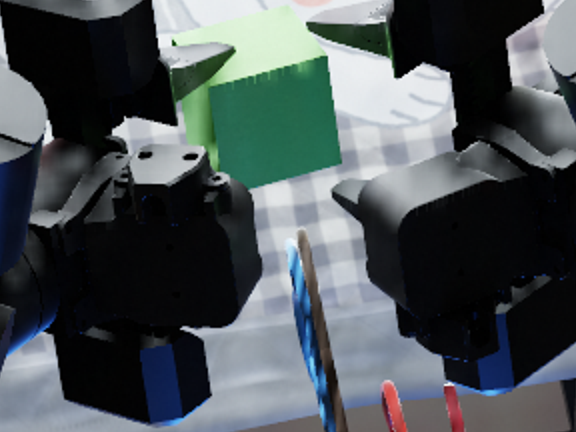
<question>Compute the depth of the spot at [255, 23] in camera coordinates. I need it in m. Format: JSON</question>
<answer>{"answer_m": 2.23}</answer>
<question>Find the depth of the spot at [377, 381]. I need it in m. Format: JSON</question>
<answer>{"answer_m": 2.36}</answer>
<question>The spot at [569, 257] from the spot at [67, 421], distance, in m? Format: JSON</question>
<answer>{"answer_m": 0.32}</answer>
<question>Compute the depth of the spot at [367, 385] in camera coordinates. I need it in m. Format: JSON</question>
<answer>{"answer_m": 2.35}</answer>
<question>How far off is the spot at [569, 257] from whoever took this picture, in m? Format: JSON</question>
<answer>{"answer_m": 2.12}</answer>
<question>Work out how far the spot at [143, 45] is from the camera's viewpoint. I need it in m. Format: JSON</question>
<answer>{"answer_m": 2.12}</answer>
